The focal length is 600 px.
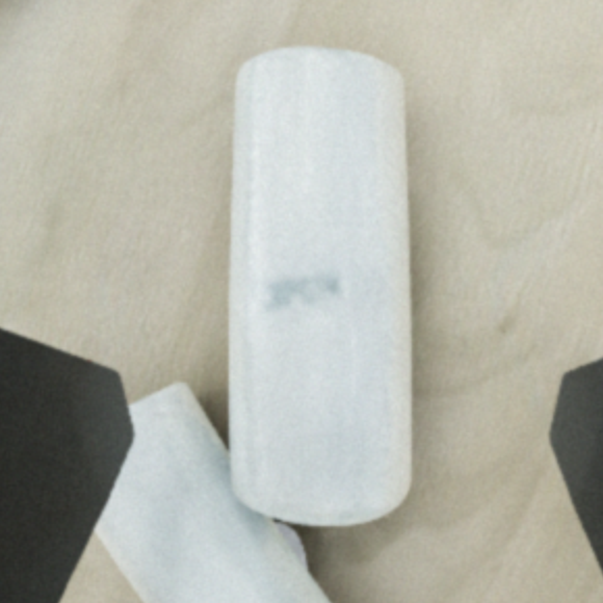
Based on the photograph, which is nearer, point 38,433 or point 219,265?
point 38,433

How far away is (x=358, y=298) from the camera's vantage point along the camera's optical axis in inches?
3.80

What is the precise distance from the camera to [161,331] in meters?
0.136

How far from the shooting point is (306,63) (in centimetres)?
9.3

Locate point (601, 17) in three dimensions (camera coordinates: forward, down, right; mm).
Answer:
(109, -62, 65)

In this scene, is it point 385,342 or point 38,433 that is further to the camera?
point 385,342

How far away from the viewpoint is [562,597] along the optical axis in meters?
0.113

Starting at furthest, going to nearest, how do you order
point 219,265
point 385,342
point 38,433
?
point 219,265, point 385,342, point 38,433

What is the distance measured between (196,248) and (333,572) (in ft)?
0.260

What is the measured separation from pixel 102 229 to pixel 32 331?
0.112 feet

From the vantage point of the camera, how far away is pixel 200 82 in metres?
0.134

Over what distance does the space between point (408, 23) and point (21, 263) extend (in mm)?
113

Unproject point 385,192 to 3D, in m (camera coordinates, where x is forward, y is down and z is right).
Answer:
(0.099, -0.018, 0.014)

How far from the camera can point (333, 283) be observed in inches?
3.76

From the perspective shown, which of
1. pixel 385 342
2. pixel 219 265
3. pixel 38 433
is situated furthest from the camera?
pixel 219 265

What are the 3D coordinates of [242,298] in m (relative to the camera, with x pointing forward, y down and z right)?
(0.100, 0.000, -0.010)

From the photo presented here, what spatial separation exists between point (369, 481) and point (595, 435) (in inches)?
1.77

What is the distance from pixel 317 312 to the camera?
95 millimetres

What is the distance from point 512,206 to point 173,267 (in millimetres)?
76

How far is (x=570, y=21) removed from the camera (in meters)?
0.111

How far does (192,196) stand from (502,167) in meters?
0.068

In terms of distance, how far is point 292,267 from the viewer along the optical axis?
0.095 m
